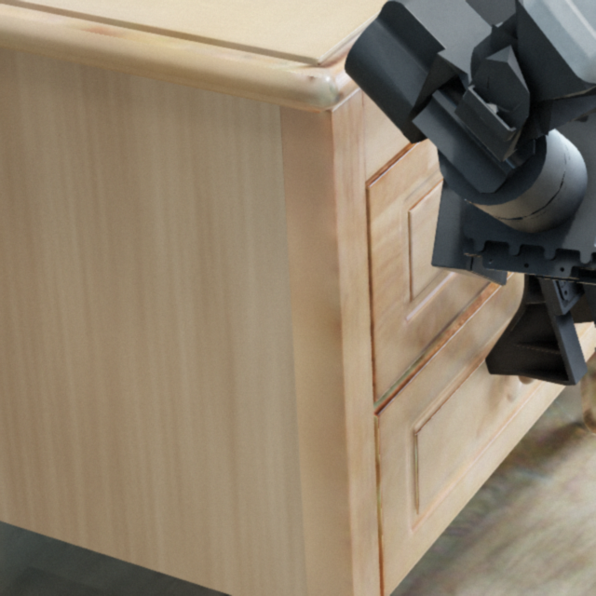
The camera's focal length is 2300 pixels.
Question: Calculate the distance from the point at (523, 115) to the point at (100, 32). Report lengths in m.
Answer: 0.32

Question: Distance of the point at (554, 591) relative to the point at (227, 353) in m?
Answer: 0.40

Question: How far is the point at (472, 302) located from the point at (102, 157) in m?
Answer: 0.29

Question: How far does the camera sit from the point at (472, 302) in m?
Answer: 1.55

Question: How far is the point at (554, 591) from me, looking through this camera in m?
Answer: 1.70

